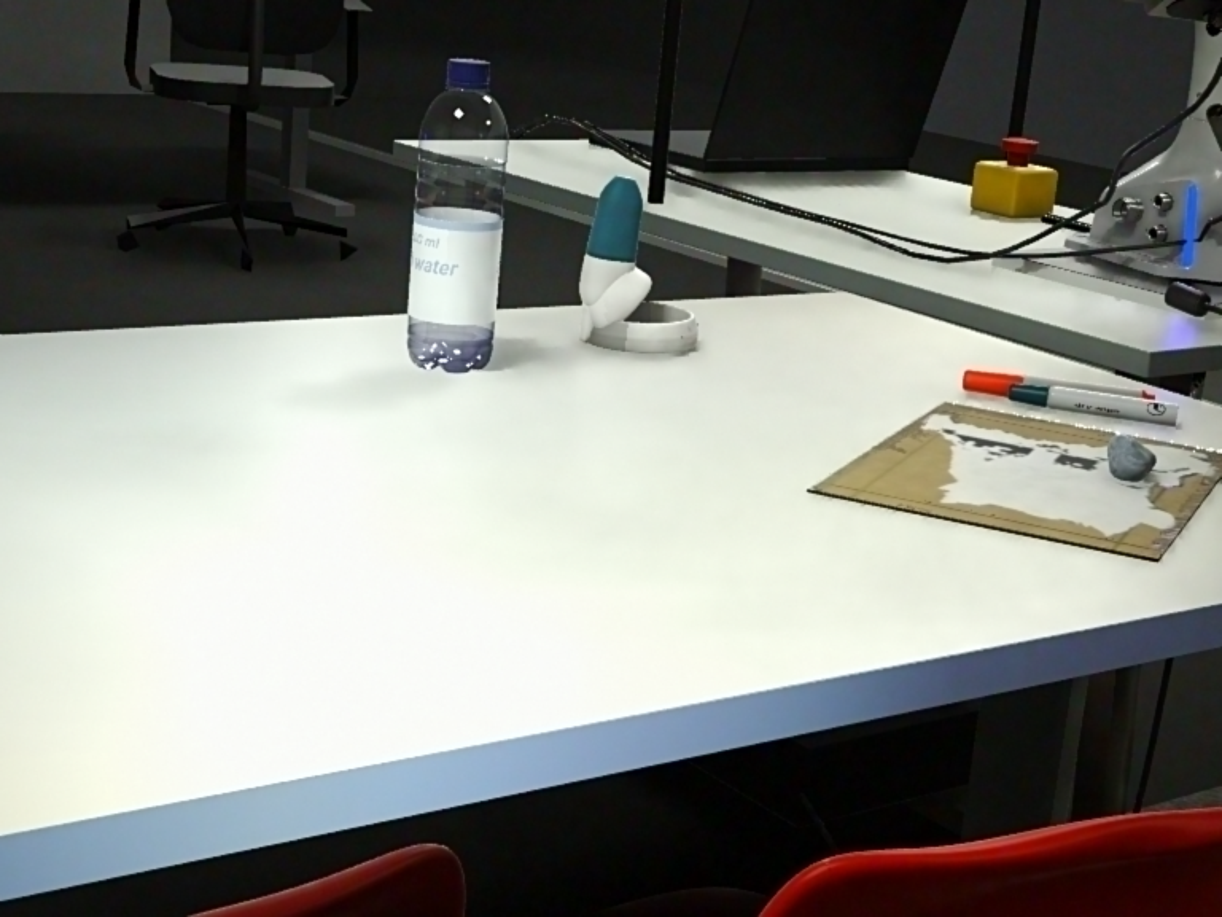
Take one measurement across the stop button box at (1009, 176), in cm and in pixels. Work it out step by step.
Physical size: about 9.3 cm
Endpoints: (974, 172), (1056, 183)
Size in the image = sqrt((1056 - 974)^2 + (183 - 172)^2) = 83 px
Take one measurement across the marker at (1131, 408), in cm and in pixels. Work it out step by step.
Physical size: about 9.3 cm
Endpoints: (1047, 396), (1177, 415)
Size in the image = sqrt((1177 - 1047)^2 + (415 - 396)^2) = 131 px
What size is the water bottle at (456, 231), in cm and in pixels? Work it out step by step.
Physical size: about 19.6 cm
Endpoints: (446, 372), (467, 89)
Size in the image = sqrt((467 - 446)^2 + (372 - 89)^2) = 284 px
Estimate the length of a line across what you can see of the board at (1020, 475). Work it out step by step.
Physical size: about 20.8 cm
Endpoints: (872, 448), (1197, 508)
Size in the image = sqrt((1197 - 872)^2 + (508 - 448)^2) = 330 px
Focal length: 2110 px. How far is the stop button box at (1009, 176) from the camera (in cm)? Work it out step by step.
Distance from the camera = focal length * physical size / size in the image = 2110 * 9.3 / 83 = 236.4 cm
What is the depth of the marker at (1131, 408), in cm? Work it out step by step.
Distance from the camera = focal length * physical size / size in the image = 2110 * 9.3 / 131 = 149.8 cm
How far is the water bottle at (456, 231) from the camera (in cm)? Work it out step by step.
Distance from the camera = focal length * physical size / size in the image = 2110 * 19.6 / 284 = 145.6 cm
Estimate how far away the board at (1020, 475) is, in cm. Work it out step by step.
Distance from the camera = focal length * physical size / size in the image = 2110 * 20.8 / 330 = 133.0 cm
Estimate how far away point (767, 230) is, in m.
2.143
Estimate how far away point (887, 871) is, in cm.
74.5
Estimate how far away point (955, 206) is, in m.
2.439
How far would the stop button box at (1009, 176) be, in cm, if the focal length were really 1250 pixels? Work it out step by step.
Distance from the camera = focal length * physical size / size in the image = 1250 * 9.3 / 83 = 140.1 cm
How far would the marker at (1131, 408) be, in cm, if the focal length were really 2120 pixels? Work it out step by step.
Distance from the camera = focal length * physical size / size in the image = 2120 * 9.3 / 131 = 150.5 cm
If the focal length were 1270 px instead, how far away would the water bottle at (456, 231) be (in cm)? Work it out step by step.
Distance from the camera = focal length * physical size / size in the image = 1270 * 19.6 / 284 = 87.6 cm
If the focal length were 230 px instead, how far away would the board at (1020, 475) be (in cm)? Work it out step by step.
Distance from the camera = focal length * physical size / size in the image = 230 * 20.8 / 330 = 14.5 cm
